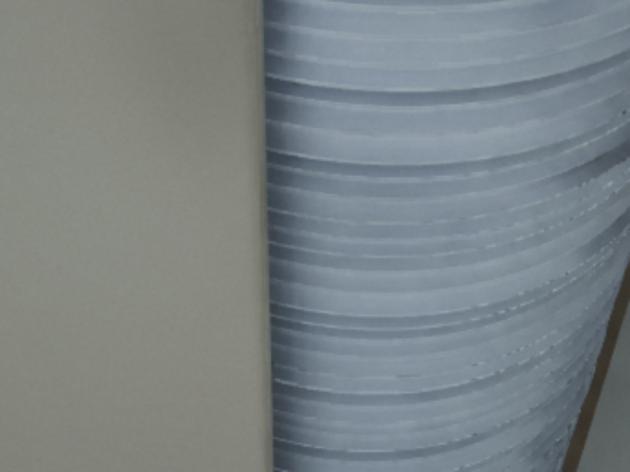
Prompt: If I'm looking through this camera, how far away is point (149, 225)? Tell me briefly.
Response: Roughly 14.1 centimetres.

Prompt: what is distance of point (442, 385) to the camera
Tell me briefly.
Response: Roughly 17.0 centimetres from the viewpoint.

Prompt: Checking: how far is point (442, 385) from point (149, 225)? Answer in a sentence.
Response: It's about 5.4 centimetres.

Prompt: How far off is point (484, 278) from whoever took this picture? Tell me briefly.
Response: 15.5 centimetres.

Prompt: Can you tell how far point (508, 55) is from the camera? Tell me briefly.
Response: 12.5 centimetres from the camera.

Prompt: Order point (279, 116) and point (182, 463) by distance to the camera: which is closest? Answer in a sentence.
Response: Pretty sure it's point (279, 116).

Prompt: What's the depth of point (158, 118) in this frame? Tell me briefly.
Response: 12.8 centimetres from the camera.

